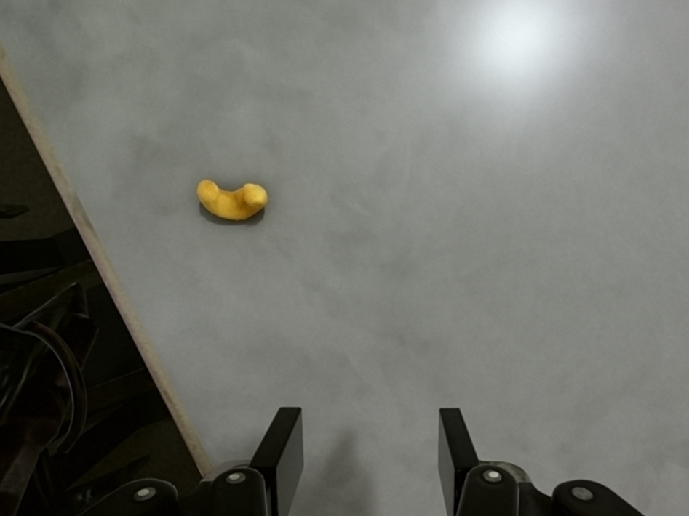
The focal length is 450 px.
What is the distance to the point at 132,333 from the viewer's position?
11.38 inches

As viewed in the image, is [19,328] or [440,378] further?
[19,328]

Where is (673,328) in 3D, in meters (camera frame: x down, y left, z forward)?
(0.044, -0.203, 0.257)

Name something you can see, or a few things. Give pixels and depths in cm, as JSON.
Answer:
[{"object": "puff", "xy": [255, 195], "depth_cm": 24.6}]

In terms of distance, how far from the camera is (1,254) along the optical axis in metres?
0.847

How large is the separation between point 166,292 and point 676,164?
31.4cm

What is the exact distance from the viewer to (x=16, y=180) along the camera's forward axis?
1088 millimetres

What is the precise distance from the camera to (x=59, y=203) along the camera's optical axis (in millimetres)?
1083

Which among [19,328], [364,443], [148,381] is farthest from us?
[148,381]

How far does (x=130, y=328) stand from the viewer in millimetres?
289

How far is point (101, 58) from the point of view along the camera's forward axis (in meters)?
0.276

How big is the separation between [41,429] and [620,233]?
0.385 meters

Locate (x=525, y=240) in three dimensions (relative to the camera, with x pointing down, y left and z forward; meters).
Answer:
(-0.011, -0.109, 0.261)

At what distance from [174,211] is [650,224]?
28.4cm

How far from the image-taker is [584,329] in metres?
0.262

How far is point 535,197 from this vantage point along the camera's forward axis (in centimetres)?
25.9

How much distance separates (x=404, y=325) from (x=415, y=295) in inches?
0.79

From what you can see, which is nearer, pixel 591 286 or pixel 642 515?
pixel 642 515
